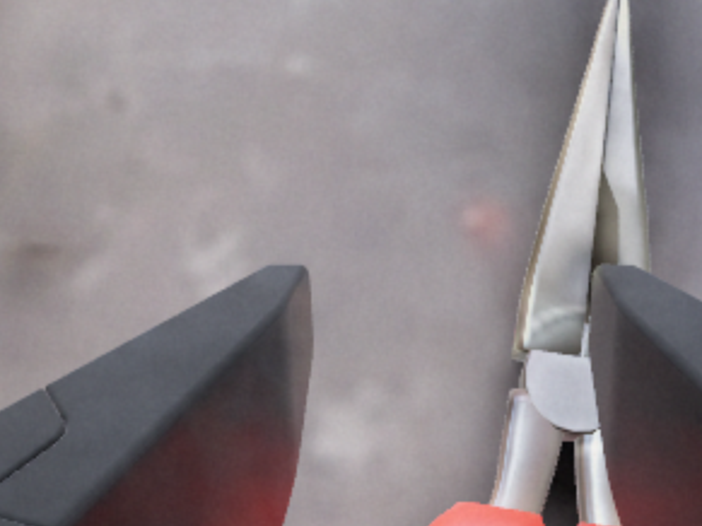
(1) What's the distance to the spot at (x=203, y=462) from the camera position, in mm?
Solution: 66 millimetres
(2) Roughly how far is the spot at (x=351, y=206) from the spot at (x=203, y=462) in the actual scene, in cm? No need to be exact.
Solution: 10 centimetres
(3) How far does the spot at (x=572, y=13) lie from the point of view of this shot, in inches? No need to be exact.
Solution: 7 inches
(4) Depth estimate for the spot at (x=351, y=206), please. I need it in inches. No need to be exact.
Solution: 6 inches
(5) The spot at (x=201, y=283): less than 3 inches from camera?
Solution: Nope
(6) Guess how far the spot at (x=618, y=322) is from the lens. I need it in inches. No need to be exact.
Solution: 3 inches
